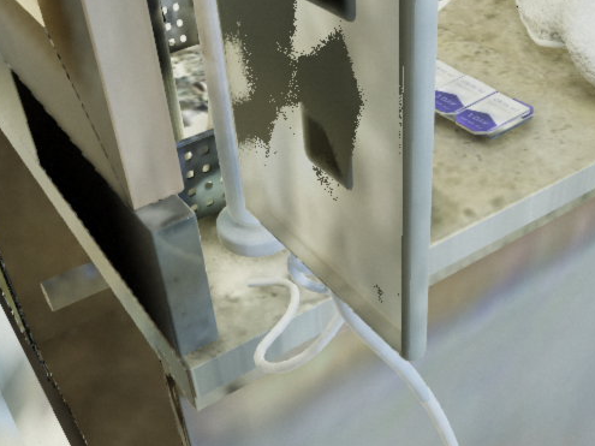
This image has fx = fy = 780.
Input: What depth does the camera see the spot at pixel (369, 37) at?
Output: Around 138 mm.
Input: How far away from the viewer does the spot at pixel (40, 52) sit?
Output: Around 350 mm.
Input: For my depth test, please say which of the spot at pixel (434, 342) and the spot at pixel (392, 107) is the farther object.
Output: The spot at pixel (434, 342).
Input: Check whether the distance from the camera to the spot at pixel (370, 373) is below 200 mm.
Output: No.
